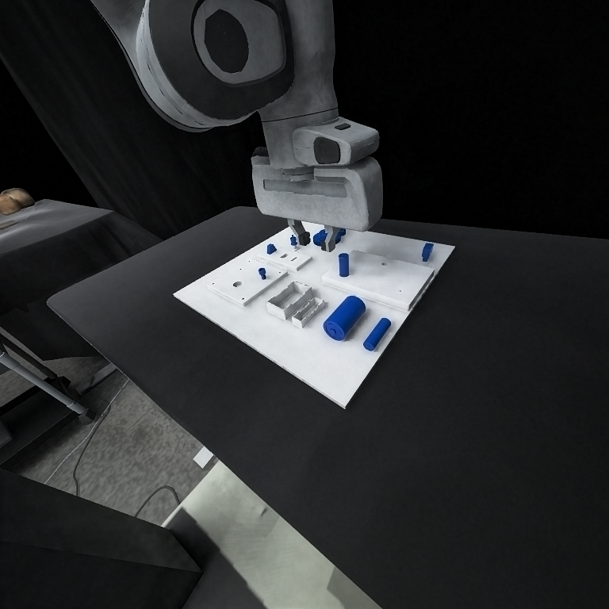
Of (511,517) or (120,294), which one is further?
(120,294)

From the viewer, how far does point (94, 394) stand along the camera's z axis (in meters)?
1.32

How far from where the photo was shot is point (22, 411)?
118.5 centimetres

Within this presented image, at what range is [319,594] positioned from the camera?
490 millimetres

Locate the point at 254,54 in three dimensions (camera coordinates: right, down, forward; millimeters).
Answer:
(-39, -195, 189)

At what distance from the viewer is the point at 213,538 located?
1.896 ft

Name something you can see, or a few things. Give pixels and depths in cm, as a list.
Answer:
- thin blue cylinder [370, 342]: 29.0 cm
- large blue cylinder [341, 321]: 30.1 cm
- cart [31, 407]: 119.3 cm

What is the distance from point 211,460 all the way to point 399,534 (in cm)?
101.5

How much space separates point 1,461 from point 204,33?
167.2 centimetres

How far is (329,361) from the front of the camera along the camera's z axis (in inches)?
11.60

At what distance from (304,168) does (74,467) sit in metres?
1.50

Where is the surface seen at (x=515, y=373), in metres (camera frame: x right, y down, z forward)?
(0.225, 0.073, 0.259)

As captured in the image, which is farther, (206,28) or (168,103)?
(168,103)

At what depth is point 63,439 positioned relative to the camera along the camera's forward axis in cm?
114.4

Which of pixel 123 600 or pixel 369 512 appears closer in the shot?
pixel 369 512

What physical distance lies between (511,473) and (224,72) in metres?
0.39

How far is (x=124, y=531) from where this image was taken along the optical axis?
0.42 metres

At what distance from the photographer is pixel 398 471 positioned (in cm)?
20.7
